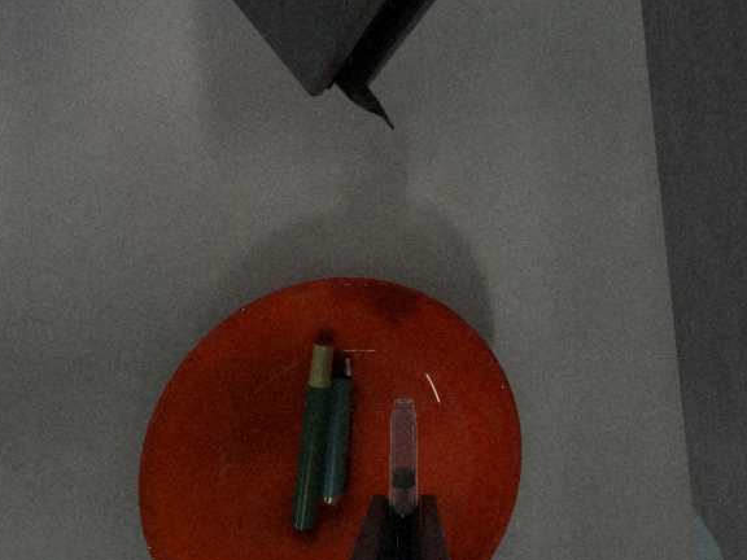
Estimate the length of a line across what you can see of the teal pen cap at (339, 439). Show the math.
True span ≈ 6.0 cm
Opposite edges: (332, 505), (346, 374)
Span in the image = √((346 - 332)² + (505 - 374)²) = 132 px
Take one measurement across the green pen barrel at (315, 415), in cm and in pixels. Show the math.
True span ≈ 8.6 cm
Opposite edges: (301, 530), (325, 340)
Span in the image = √((325 - 301)² + (530 - 340)²) = 192 px
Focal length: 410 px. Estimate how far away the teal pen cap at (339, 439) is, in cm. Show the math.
Distance = focal length × true span / span in the image = 410 × 6.0 / 132 = 18.6 cm
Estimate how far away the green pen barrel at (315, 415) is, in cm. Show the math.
Distance = focal length × true span / span in the image = 410 × 8.6 / 192 = 18.4 cm
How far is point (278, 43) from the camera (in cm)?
9.0
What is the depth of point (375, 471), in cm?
20.7
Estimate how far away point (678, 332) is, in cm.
113.0
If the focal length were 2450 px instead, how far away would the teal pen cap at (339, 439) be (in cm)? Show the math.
Distance = focal length × true span / span in the image = 2450 × 6.0 / 132 = 111.4 cm
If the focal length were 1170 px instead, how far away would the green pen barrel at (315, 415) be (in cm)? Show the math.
Distance = focal length × true span / span in the image = 1170 × 8.6 / 192 = 52.4 cm
